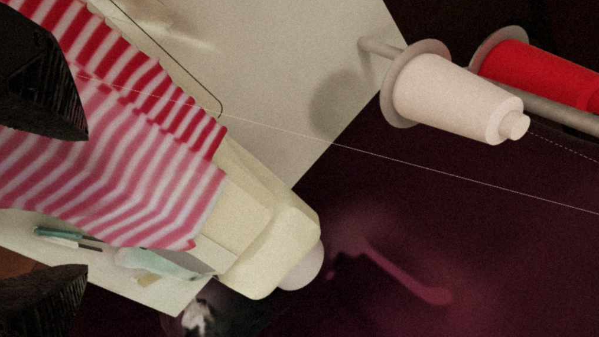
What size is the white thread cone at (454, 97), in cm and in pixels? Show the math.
Physical span ≈ 12.9 cm
Opposite edges: (397, 78), (529, 122)
Span in pixels = √((529 - 397)² + (122 - 78)²) = 139 px
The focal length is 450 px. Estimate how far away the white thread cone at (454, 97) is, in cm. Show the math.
Distance = focal length · physical span / span in pixels = 450 · 12.9 / 139 = 41.8 cm
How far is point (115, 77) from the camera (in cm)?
28.9
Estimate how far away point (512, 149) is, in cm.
93.3
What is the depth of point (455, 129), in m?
0.422
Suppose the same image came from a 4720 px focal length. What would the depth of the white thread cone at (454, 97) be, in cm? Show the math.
Distance = focal length · physical span / span in pixels = 4720 · 12.9 / 139 = 438.0 cm
